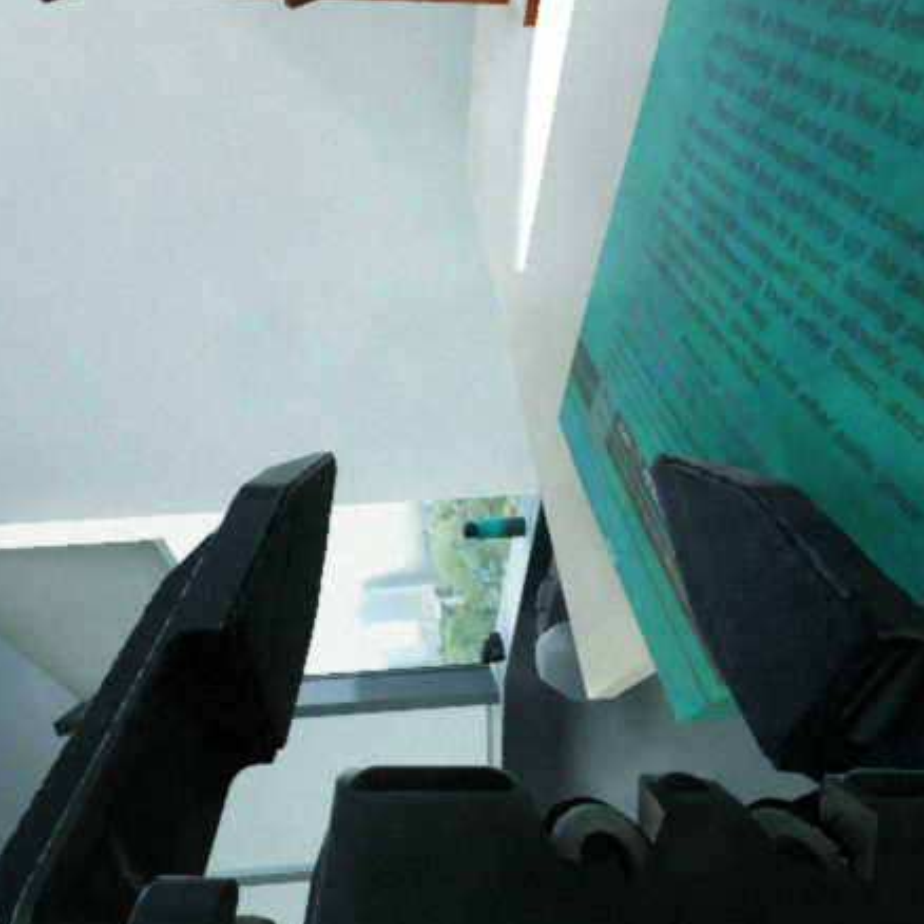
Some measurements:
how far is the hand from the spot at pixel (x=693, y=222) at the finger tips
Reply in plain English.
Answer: Measured at the fingertips, my distance to the spot at pixel (x=693, y=222) is 113 mm.
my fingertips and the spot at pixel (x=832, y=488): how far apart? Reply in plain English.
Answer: From the end effector fingertips to the spot at pixel (x=832, y=488) it is 84 mm.
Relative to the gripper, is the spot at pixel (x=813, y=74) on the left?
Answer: Nope.
